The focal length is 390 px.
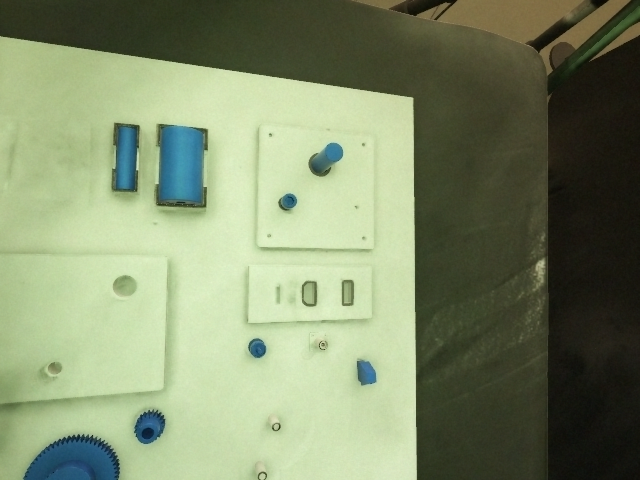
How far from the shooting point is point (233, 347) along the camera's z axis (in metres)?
0.333

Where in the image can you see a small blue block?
[367,377]

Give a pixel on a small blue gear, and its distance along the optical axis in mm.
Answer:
[146, 435], 297 mm

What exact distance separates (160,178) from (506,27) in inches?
60.71

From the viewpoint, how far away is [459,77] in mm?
426

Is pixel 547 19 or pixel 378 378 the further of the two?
pixel 547 19

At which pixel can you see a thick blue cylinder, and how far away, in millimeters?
(181,178), 297 millimeters

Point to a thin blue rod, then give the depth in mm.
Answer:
(130, 152), 305 mm

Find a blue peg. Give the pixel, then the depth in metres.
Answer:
[326, 157], 0.316 metres

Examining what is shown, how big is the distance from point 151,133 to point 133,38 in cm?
8.5

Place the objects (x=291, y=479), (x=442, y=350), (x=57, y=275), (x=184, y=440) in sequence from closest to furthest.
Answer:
1. (x=57, y=275)
2. (x=184, y=440)
3. (x=291, y=479)
4. (x=442, y=350)

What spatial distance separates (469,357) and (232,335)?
0.820ft

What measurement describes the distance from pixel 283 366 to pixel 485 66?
0.390 m

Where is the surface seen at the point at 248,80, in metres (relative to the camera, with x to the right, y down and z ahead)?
(-0.065, -0.145, 0.350)

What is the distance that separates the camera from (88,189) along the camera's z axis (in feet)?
1.008

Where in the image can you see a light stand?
(567, 67)

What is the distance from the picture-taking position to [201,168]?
0.313m

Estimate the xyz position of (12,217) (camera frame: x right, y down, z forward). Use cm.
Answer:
(-23.2, -1.7, 29.1)

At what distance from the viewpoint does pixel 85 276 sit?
0.956ft

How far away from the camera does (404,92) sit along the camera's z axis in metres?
0.404

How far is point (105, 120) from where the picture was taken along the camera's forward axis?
31.4 centimetres

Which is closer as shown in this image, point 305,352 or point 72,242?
point 72,242

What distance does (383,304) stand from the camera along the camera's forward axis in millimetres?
377
